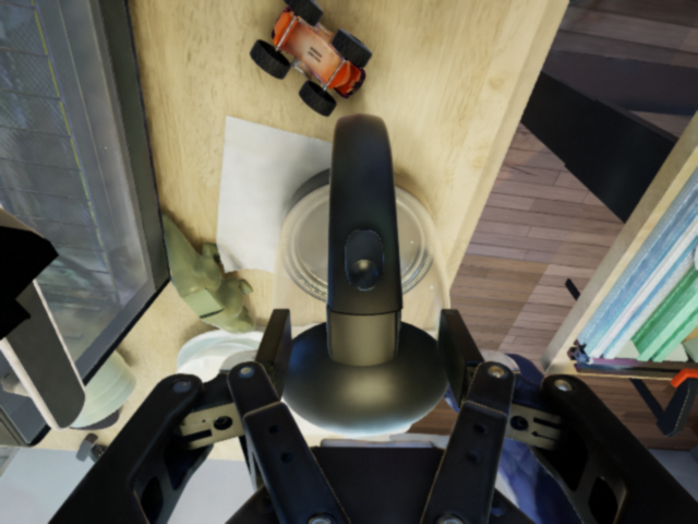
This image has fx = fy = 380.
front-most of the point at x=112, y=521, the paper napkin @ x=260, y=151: point at x=112, y=521
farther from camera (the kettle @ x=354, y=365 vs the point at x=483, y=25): point at x=483, y=25
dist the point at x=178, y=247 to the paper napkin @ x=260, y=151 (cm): 12.4
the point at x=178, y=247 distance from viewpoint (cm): 36.3
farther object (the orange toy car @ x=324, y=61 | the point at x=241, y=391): orange toy car @ x=324, y=61
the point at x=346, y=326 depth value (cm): 20.0
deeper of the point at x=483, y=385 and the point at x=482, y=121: point at x=482, y=121
